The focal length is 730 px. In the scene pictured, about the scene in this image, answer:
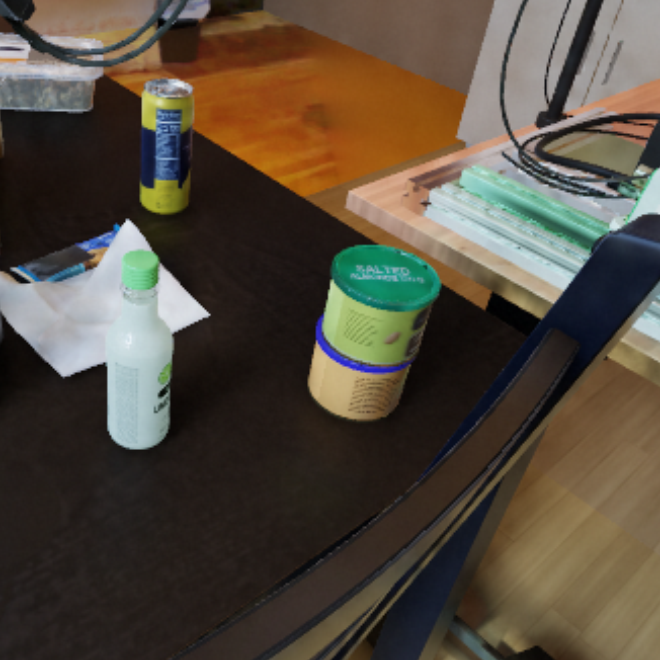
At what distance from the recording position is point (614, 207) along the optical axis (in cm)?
104.5

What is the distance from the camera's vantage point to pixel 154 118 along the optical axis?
2.582ft

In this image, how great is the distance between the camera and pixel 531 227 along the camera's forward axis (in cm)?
94.2

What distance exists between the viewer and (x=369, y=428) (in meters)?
0.635

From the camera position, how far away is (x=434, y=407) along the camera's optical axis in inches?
26.40

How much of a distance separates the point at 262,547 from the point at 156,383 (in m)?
0.140

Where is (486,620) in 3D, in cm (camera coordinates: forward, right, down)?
(135.8, 27.8, 52.7)

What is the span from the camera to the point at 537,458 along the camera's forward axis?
1715 millimetres

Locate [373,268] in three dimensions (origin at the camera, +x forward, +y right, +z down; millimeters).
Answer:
(599, 33, -49)

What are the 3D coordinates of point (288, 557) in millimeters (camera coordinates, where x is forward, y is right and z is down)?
(515, -31, 161)

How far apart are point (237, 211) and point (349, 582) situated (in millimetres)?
705

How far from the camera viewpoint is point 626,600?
4.759 feet

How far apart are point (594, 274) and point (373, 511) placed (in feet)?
0.921

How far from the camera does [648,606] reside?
144.9 cm

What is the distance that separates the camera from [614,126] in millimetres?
1421

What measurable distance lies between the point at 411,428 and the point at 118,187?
497 mm
